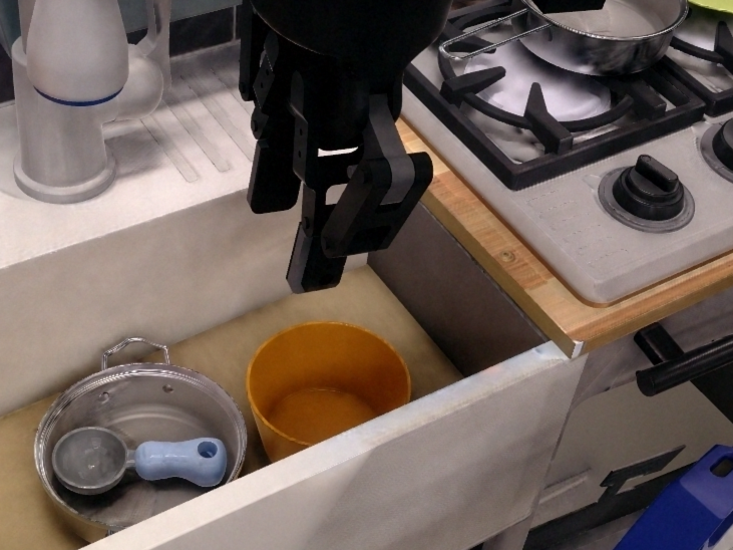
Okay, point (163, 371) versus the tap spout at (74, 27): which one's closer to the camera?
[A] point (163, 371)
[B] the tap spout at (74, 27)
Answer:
[B] the tap spout at (74, 27)
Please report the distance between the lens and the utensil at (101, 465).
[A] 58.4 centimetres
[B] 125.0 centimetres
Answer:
[A] 58.4 centimetres
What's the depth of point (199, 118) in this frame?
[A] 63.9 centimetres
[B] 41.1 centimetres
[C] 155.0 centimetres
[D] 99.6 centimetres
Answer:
[A] 63.9 centimetres
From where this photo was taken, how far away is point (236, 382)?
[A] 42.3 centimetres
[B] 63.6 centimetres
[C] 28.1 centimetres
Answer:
[B] 63.6 centimetres
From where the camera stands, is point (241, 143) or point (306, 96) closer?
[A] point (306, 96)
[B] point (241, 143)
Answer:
[A] point (306, 96)
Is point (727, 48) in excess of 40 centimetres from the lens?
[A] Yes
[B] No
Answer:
[A] Yes
